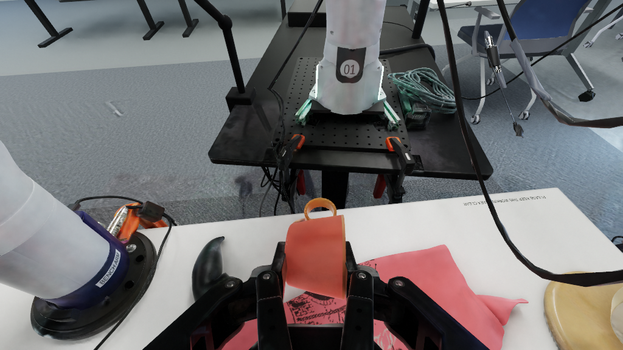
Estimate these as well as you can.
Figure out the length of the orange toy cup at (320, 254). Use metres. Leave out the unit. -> 0.073
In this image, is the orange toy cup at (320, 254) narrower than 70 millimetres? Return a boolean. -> true
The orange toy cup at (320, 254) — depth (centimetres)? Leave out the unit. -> 15.5
